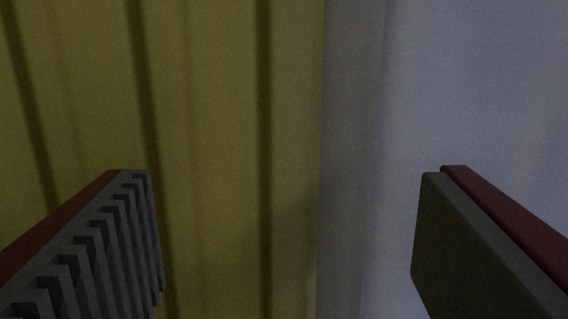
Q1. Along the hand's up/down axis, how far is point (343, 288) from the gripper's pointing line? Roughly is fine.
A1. down by 0.04 m

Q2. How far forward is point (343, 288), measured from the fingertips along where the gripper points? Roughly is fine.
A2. roughly 0.04 m

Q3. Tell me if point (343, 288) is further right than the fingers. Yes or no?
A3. yes

